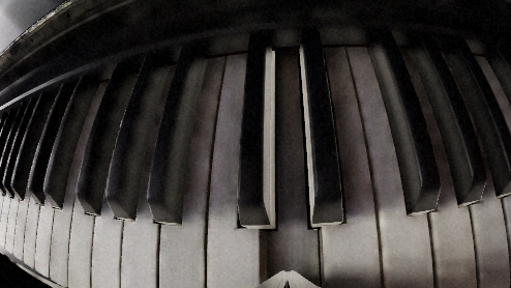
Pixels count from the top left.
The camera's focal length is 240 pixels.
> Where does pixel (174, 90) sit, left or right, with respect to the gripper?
left
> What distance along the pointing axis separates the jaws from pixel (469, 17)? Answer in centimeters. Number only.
5.9
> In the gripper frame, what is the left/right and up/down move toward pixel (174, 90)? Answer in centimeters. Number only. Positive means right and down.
-5.6, -7.0
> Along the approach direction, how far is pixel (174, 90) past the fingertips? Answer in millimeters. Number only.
46
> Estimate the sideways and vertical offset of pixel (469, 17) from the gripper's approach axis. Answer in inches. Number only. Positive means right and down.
4.4, -4.7
